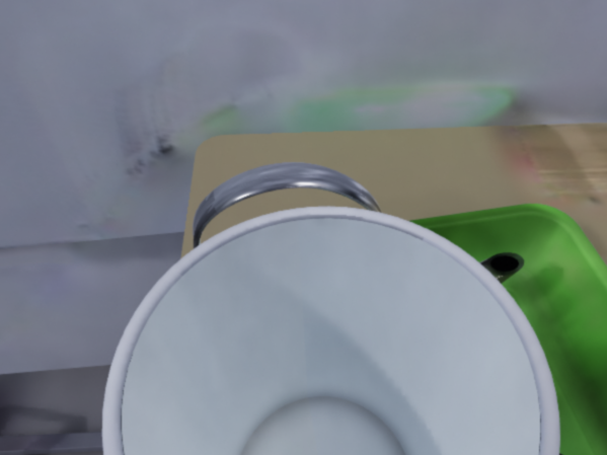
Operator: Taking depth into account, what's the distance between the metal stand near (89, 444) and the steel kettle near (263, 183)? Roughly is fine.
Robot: 94 cm.
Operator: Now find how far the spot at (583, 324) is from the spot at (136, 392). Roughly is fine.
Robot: 30 cm.
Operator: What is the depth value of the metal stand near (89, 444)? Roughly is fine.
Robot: 93 cm.
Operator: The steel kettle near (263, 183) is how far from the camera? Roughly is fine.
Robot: 19 cm.
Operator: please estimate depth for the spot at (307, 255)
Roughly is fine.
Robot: 11 cm.
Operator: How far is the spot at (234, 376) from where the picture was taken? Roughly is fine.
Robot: 13 cm.
